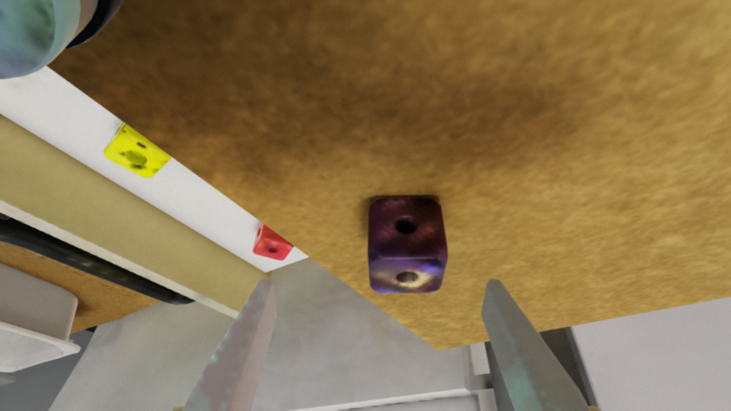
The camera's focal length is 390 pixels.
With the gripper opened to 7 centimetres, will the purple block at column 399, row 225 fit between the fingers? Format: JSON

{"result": true}

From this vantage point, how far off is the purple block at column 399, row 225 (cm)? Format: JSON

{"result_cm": 18.6}

